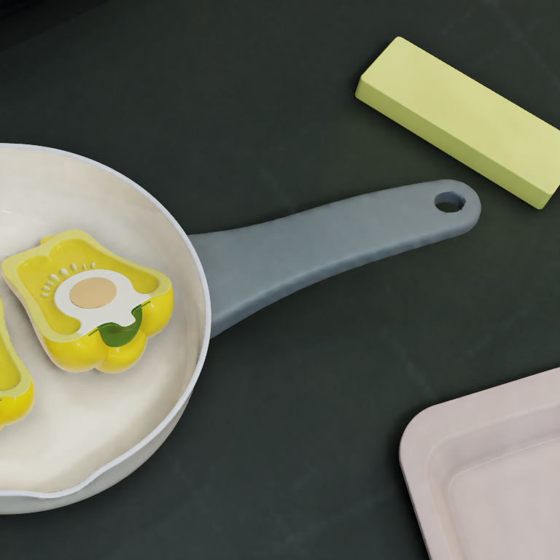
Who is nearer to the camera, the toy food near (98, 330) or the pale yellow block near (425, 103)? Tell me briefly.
The toy food sits closer.
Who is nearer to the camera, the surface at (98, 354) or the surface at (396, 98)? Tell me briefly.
The surface at (98, 354) sits closer.
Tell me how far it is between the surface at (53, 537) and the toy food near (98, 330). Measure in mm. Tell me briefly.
It's about 59 millimeters.
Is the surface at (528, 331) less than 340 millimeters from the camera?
No
